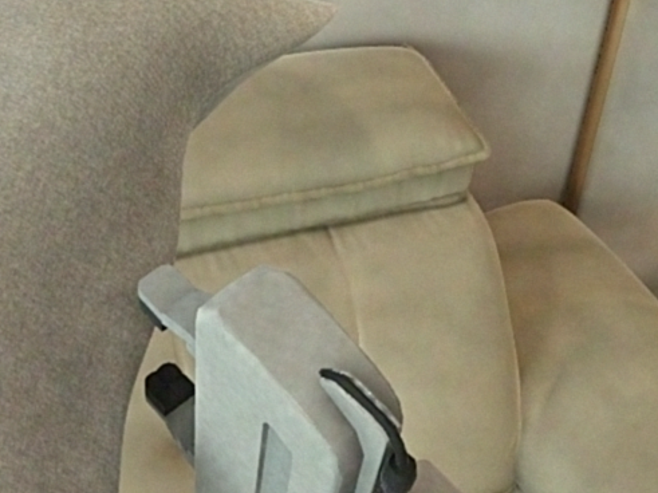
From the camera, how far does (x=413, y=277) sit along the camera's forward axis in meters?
1.363

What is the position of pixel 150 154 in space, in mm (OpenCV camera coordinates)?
(-78, -40, 523)

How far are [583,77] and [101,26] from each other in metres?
1.256

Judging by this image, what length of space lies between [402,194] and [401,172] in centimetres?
5.4

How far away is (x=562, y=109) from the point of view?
169.9 centimetres

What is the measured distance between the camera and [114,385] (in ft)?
1.586

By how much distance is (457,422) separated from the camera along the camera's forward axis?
1.390 meters

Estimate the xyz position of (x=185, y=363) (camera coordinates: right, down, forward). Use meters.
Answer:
(-0.152, 0.125, 1.266)

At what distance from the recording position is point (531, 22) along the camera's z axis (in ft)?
5.186

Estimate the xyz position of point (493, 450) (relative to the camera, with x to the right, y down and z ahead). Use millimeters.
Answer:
(194, 241, 1422)

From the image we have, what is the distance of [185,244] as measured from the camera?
1.292 meters

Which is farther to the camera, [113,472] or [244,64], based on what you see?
[244,64]

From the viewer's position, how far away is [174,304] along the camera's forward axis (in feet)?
1.515

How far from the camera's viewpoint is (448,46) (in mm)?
1548

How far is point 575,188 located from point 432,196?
0.469 meters

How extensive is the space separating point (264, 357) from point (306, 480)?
0.161 ft

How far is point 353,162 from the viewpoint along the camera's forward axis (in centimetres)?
132.5

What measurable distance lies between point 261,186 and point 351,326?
187mm

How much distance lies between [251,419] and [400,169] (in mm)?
935
